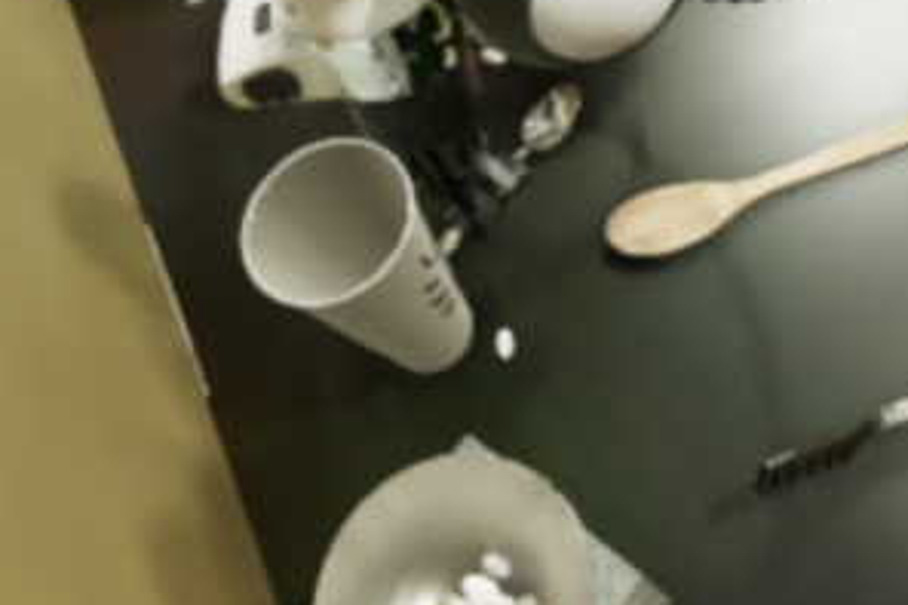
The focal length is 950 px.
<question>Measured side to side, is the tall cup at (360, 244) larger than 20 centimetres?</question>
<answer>No.</answer>
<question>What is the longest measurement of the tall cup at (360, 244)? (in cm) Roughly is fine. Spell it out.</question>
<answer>Fourteen centimetres.</answer>
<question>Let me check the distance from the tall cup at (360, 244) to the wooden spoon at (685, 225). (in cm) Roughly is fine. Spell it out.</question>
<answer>Twenty-one centimetres.</answer>
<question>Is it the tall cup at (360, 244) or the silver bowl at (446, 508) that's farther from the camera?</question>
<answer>The tall cup.</answer>
